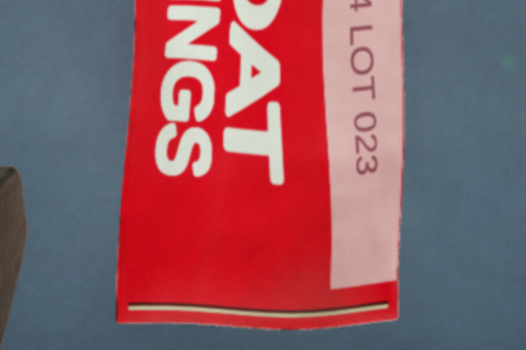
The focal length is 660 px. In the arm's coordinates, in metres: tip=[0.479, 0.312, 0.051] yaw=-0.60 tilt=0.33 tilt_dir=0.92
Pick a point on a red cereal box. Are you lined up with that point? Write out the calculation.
Red cereal box: pixel (253, 9)
Spot straight below the gripper: (307, 207)
Gap right in the picture ≈ -0.007 m
Gap up in the picture ≈ 0.026 m
Picture right, in the arm's axes = (cos(yaw), sin(yaw)) = (cos(-0.60), sin(-0.60)) = (0.825, -0.565)
Picture up, in the arm's axes = (-sin(yaw), cos(yaw)) = (0.565, 0.825)
Move = gap right * picture right + gap up * picture up = -0.007 * (0.825, -0.565) + 0.026 * (0.565, 0.825) = (0.009, 0.025) m
Target = tip + move = (0.479, 0.312) + (0.009, 0.025) = (0.488, 0.337) m
Length of the move = sqrt(0.009^2 + 0.025^2) = 0.027 m
Lined up (within 0.02 m)? 0.027 >= 0.02, so no
